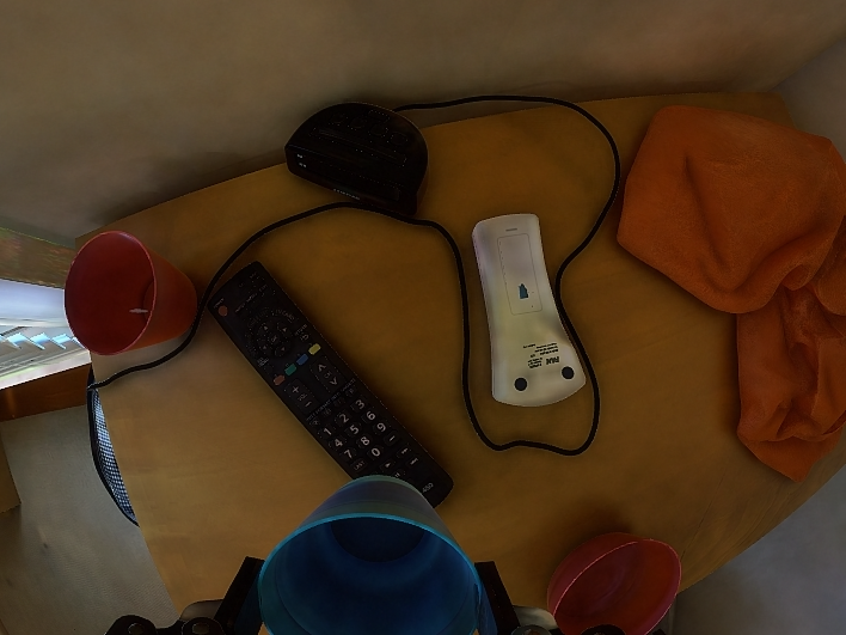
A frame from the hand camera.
**how far from the black remote control at pixel 265,312 are the gripper tips right now
[cm] Number only.**
18.7

**The black alarm clock within 50 cm of the fingers' ends? (yes/no)**
yes

**How much must you move, and which ways, to put your fingers on the white fan remote control at pixel 555,370 in cm?**
11.5 right, 5.2 up, 12.3 forward

**For a straight-on approach to the black cable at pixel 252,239, what lateral and vertical repositioning does the gripper need first in cm?**
9.3 left, 14.1 up

**Can you tell me the distance from the gripper's fingers to the orange towel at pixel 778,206 in cm? Number only.**
36.3

**How far sideways, vertically and forward or back is the red cup at pixel 157,298 from the tool tip in cm?**
12.9 left, 10.0 up, 8.9 forward

